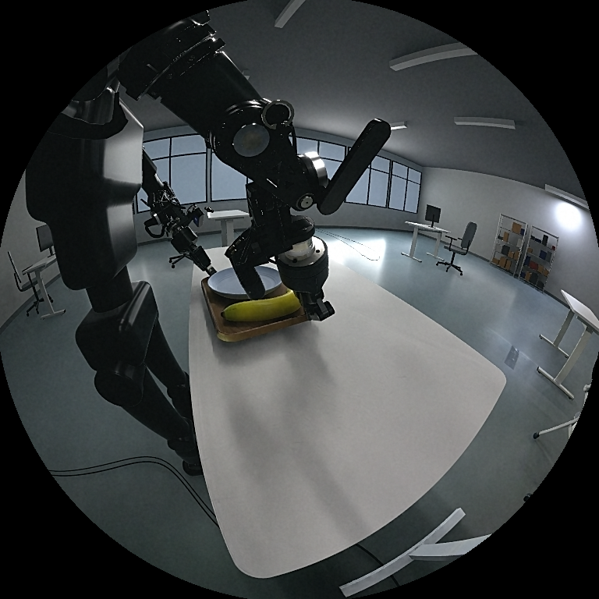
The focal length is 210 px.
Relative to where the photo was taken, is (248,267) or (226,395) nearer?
(248,267)

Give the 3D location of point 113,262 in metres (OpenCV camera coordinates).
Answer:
(-0.357, -0.071, 0.285)

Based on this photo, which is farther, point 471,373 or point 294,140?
point 471,373

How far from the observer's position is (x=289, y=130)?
11.4 cm

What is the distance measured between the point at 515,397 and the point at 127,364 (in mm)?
2230

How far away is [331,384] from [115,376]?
430 millimetres

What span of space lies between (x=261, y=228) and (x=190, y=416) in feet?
3.10

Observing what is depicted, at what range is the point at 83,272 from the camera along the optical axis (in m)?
0.24

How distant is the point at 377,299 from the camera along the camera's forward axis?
59.8 cm

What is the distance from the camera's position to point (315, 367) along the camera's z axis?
1.162ft

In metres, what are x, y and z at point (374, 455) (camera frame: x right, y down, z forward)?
(0.098, 0.203, 0.207)

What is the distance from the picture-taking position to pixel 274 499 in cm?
15.7

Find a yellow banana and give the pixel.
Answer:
[261, 307]

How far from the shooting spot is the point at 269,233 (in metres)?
0.22

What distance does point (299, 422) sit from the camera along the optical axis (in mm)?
257

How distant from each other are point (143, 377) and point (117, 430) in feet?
3.02

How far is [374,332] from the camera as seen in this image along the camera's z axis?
1.478 feet

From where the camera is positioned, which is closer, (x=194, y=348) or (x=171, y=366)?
(x=194, y=348)
